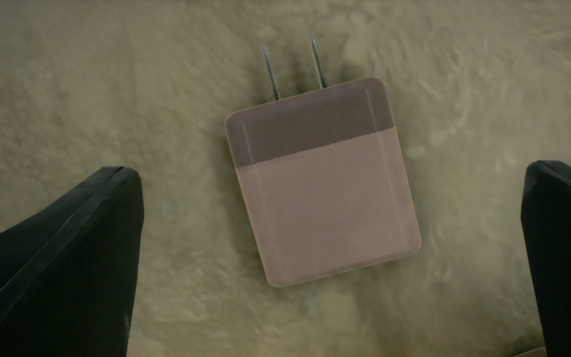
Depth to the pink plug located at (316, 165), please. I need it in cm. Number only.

15.6

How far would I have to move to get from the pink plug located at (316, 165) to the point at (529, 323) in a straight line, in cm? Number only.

8.2

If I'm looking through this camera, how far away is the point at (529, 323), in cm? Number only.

18.4

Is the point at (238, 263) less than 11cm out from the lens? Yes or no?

No

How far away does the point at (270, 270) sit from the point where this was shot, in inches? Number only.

6.3

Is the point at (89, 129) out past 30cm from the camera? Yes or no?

No

